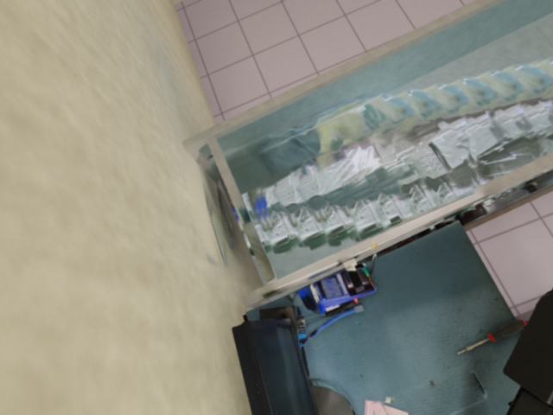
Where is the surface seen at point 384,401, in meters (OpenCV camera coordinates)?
(0.246, 0.444, 0.827)

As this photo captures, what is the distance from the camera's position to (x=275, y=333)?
0.698 metres

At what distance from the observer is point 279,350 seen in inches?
26.95

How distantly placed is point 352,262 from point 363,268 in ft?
0.127

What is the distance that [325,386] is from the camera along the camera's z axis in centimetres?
85.1

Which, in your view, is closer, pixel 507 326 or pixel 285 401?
pixel 285 401

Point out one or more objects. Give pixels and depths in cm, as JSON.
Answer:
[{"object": "blue electronic gadget", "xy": [325, 295], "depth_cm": 88.0}, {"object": "blue cable", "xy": [357, 309], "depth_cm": 89.0}]

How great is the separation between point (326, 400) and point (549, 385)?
0.457 meters

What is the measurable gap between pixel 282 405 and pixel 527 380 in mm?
387

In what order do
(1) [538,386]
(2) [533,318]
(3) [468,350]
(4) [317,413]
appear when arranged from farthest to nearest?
(3) [468,350] → (4) [317,413] → (2) [533,318] → (1) [538,386]

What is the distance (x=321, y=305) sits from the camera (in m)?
0.874

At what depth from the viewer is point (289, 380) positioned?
2.225 ft

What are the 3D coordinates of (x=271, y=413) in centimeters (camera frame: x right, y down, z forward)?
(-0.7, 30.4, 53.3)

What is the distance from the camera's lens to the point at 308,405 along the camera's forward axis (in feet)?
2.403

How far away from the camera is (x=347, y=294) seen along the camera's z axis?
87.8 cm

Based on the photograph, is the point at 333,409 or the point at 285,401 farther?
the point at 333,409

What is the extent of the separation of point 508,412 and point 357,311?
0.354 m

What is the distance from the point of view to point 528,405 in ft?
1.880
